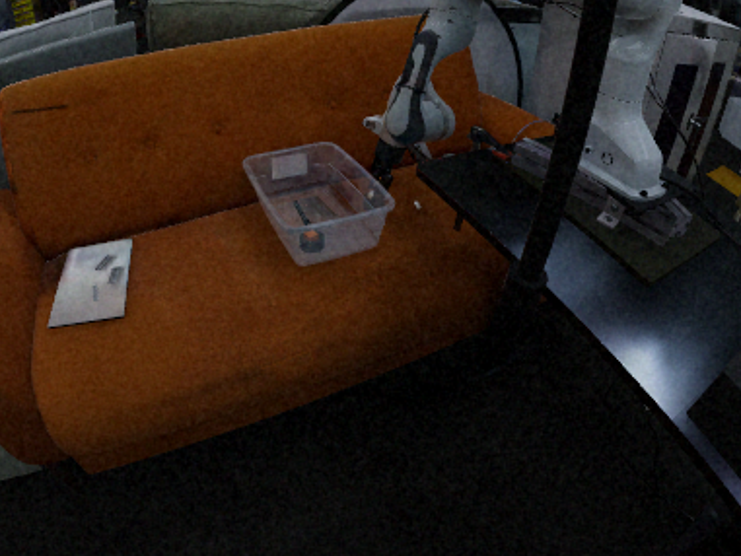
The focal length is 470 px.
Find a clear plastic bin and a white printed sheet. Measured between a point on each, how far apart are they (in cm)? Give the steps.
Clear plastic bin: at (345, 224), depth ~ 102.9 cm
White printed sheet: at (113, 298), depth ~ 101.8 cm
Difference in the image plane ~ 55.5 cm
Depth difference = 102.9 - 101.8 = 1.1 cm
Total distance = sqrt(difference in the image plane**2 + depth difference**2) = sqrt(55.5**2 + 1.1**2) = 55.5 cm
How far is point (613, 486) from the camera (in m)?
1.055
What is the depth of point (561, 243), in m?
0.682
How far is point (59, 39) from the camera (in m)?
1.361
